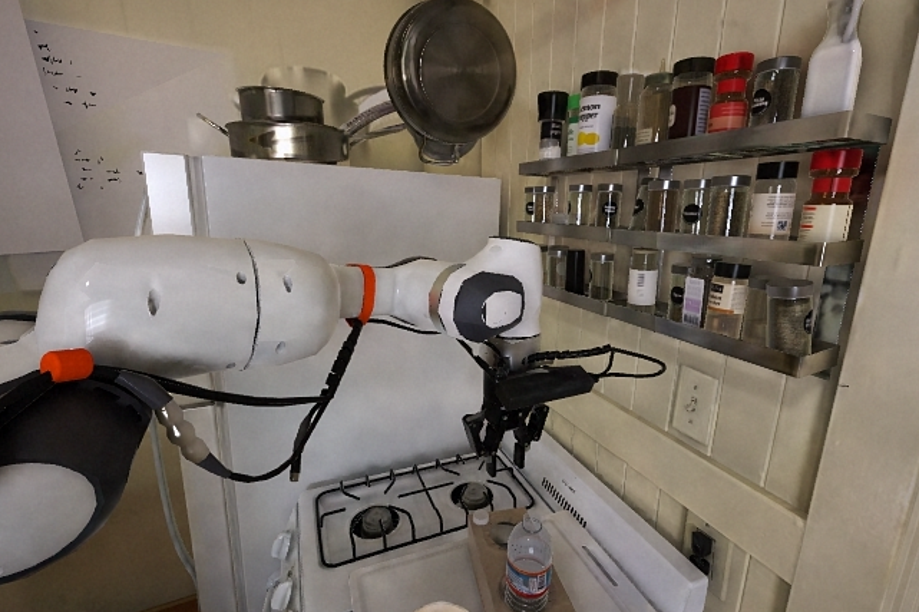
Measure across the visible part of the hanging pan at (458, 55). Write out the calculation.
Real span ≈ 24.0 cm
Endpoints: (394, 105), (501, 24)
Span in the image = √((501 - 394)² + (105 - 24)²) = 134 px
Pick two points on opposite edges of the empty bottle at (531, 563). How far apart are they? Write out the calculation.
Real span ≈ 6.3 cm
Endpoints: (506, 562), (551, 564)
Span in the image = √((551 - 506)² + (564 - 562)²) = 45 px
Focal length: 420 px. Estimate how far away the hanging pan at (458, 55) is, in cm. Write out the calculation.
Distance from the camera = focal length · real span / span in the image = 420 · 24.0 / 134 = 75.2 cm
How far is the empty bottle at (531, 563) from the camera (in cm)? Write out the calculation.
Distance from the camera = focal length · real span / span in the image = 420 · 6.3 / 45 = 58.8 cm
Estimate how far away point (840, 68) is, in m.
0.43
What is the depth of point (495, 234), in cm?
110.0
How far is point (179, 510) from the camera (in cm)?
163.1
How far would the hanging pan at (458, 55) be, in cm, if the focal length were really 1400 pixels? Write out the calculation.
Distance from the camera = focal length · real span / span in the image = 1400 · 24.0 / 134 = 250.7 cm
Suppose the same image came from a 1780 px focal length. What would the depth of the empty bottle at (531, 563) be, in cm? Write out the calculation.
Distance from the camera = focal length · real span / span in the image = 1780 · 6.3 / 45 = 249.2 cm
